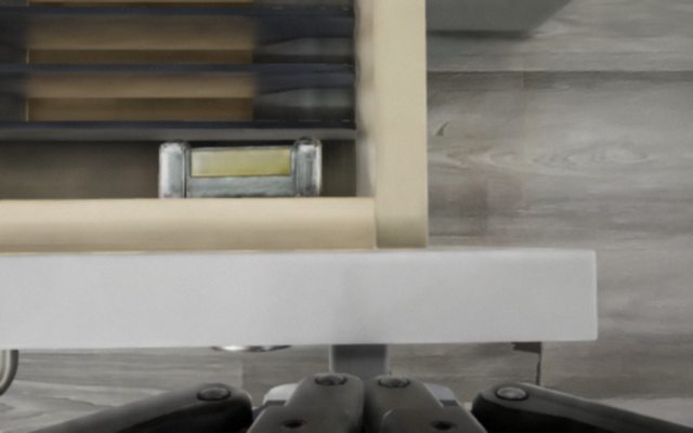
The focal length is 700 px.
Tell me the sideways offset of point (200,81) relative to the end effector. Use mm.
left: 48

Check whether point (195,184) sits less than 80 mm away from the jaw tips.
Yep.

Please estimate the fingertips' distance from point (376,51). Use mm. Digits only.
77

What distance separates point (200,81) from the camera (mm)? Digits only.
217

